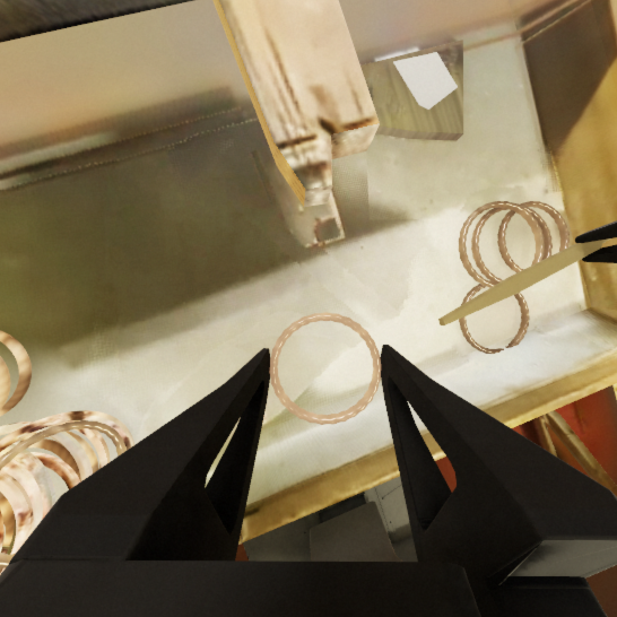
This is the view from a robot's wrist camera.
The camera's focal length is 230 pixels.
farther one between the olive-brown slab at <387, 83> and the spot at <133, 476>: the olive-brown slab at <387, 83>
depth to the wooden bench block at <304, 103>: 2.1 inches
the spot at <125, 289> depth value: 6.3 inches
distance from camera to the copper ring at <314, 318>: 4.4 inches
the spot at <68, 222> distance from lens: 6.1 inches
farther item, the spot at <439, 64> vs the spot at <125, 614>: the spot at <439, 64>
